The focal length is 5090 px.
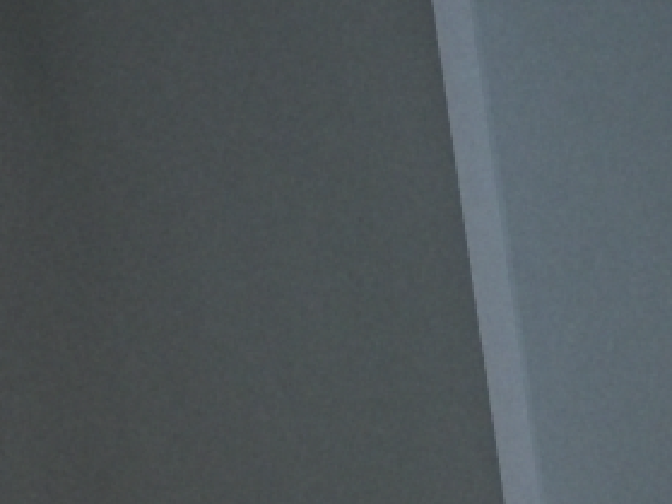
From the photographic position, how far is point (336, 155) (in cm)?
194.3

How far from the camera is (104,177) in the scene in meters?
2.294

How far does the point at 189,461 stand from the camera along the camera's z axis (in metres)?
2.298

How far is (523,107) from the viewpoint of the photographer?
170.3cm

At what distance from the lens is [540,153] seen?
1711mm

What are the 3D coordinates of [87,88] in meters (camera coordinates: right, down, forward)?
(-0.111, -0.073, 2.276)

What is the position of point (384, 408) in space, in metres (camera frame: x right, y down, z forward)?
(0.019, 0.061, 1.980)

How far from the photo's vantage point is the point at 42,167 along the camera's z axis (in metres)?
2.403

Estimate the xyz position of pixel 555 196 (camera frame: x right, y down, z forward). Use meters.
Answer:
(0.074, -0.019, 1.720)

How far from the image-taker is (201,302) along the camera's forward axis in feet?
7.209

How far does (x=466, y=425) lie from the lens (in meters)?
1.886

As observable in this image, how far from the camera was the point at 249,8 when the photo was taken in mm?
1997
